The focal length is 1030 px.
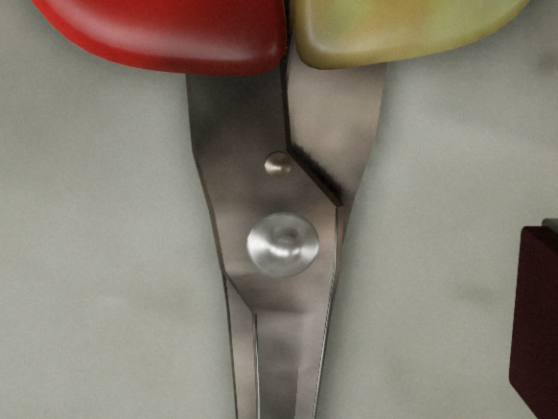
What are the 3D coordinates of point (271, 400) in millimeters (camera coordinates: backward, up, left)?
(-171, -32, 1)

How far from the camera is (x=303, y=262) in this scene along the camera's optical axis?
0.524ft

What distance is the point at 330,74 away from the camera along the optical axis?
15.2 centimetres

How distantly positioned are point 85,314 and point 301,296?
0.04m

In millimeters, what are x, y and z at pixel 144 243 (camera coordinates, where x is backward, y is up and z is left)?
(-165, -5, 22)

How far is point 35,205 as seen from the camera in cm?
16.0

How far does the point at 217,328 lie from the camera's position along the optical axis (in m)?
0.17

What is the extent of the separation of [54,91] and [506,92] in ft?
0.23

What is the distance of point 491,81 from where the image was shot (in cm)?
16.3

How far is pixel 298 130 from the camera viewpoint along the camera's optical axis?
0.510 ft

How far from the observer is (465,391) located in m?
0.18

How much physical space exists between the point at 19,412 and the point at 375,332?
0.06 metres

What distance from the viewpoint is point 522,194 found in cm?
17.1

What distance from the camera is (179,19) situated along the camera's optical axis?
143mm

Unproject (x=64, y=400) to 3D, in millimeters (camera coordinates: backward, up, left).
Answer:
(-174, -33, 37)
